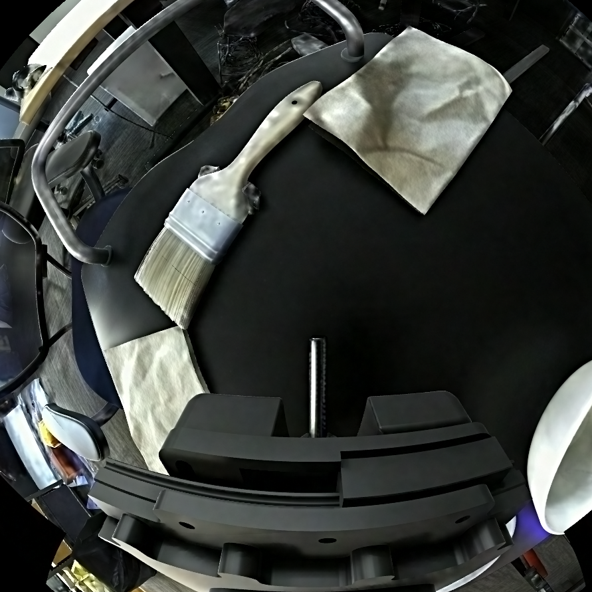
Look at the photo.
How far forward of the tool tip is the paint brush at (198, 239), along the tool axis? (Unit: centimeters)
5.9 cm.
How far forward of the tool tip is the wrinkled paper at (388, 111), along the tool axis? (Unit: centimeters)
7.8 cm.
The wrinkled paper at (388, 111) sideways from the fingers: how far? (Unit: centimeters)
5.0 cm to the right.
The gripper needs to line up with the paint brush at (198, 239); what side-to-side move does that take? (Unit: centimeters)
7.8 cm to the left.
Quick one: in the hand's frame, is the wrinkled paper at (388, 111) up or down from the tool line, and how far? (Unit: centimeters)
19.9 cm up.
